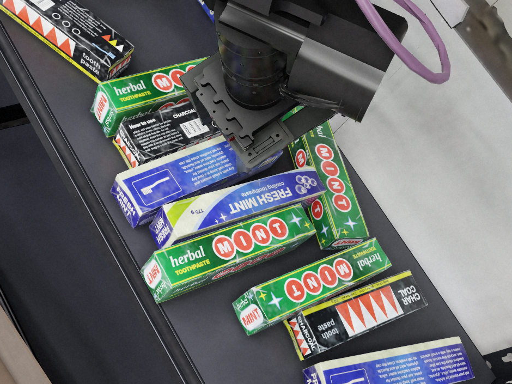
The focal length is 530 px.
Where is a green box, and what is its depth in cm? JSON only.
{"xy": [192, 255], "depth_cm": 48.9}
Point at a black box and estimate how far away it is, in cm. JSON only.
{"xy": [310, 321], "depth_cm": 52.4}
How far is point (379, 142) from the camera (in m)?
0.691
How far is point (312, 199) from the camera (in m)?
0.614
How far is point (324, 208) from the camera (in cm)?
61.3
